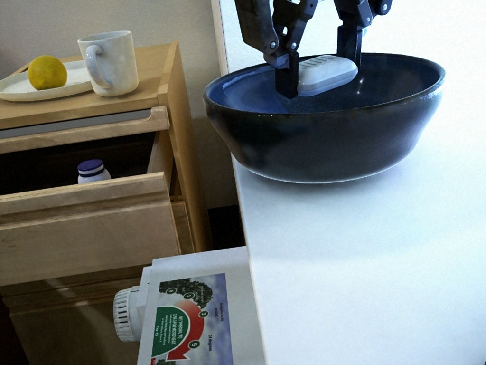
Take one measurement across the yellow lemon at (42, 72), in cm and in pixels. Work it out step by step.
Real size ≈ 6.6 cm
Opposite edges: (28, 75), (65, 69)
Size in pixels = sqrt((65 - 28)^2 + (75 - 69)^2) = 37 px
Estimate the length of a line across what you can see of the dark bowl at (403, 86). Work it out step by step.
Real size ≈ 15.0 cm
Opposite edges: (216, 131), (438, 107)
Size in pixels = sqrt((438 - 216)^2 + (131 - 107)^2) = 223 px
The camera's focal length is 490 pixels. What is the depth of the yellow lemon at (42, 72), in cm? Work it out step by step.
Depth = focal length * real size / size in pixels = 490 * 6.6 / 37 = 87.4 cm
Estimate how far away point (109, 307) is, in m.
0.98
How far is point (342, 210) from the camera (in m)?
0.33
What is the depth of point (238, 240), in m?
1.79
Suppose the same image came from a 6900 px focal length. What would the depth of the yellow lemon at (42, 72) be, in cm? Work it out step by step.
Depth = focal length * real size / size in pixels = 6900 * 6.6 / 37 = 1230.8 cm
